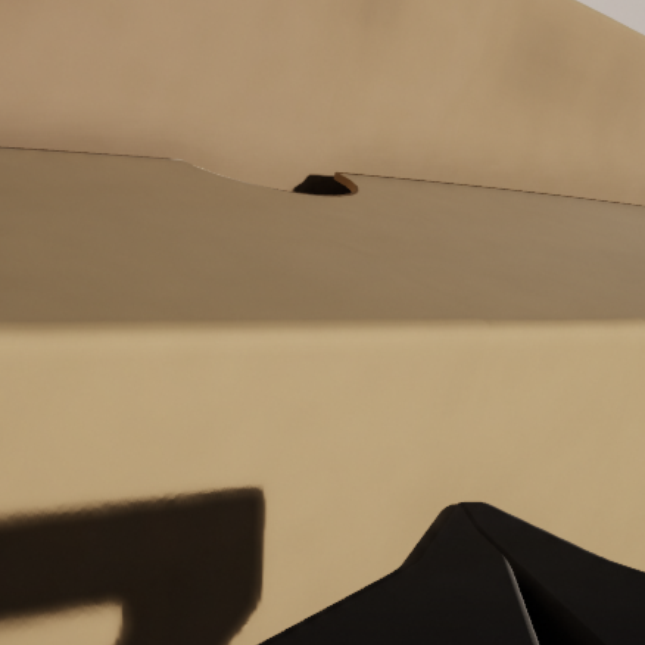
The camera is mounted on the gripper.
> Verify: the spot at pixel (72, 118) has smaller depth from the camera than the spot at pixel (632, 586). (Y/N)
N.
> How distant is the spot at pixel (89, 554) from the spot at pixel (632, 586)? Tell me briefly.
Just about 63 mm.
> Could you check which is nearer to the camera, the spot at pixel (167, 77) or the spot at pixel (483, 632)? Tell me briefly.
The nearer one is the spot at pixel (483, 632).
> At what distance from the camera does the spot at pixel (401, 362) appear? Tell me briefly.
Around 150 mm.
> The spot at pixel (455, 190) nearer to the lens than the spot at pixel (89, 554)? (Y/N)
N.
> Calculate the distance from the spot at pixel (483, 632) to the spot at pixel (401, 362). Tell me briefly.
Looks like 78 mm.
